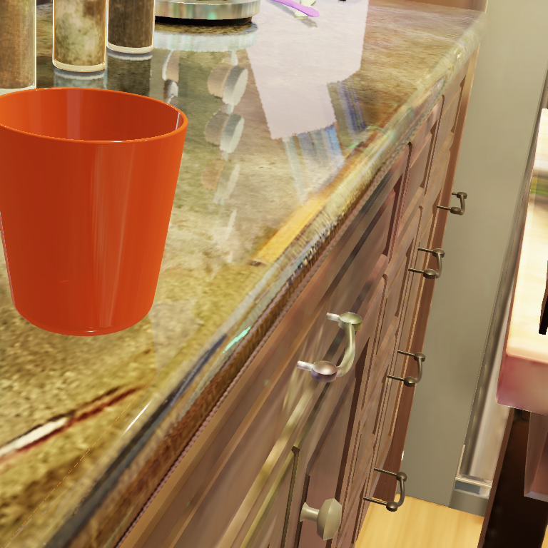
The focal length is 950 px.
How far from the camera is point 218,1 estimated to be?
41.13 inches

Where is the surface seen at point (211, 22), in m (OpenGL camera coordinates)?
(-0.069, 0.277, -1.044)

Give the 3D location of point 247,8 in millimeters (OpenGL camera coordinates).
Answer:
(-29, 298, -1066)

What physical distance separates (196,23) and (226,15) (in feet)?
0.11

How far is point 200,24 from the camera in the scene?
3.410 feet

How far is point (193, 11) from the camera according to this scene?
1023 mm

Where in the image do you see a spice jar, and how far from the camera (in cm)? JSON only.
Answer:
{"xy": [85, 16], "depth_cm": 76.5}

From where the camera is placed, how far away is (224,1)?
3.440ft

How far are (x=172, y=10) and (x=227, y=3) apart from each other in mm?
63

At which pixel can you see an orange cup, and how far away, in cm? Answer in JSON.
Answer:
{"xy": [66, 262], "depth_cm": 35.2}

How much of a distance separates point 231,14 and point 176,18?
62mm

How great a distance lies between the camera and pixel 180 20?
3.385 ft

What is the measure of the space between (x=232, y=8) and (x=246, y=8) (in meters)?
0.02

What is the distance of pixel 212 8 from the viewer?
1030 millimetres

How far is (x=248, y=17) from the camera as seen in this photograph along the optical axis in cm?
109.1

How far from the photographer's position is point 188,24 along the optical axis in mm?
1036
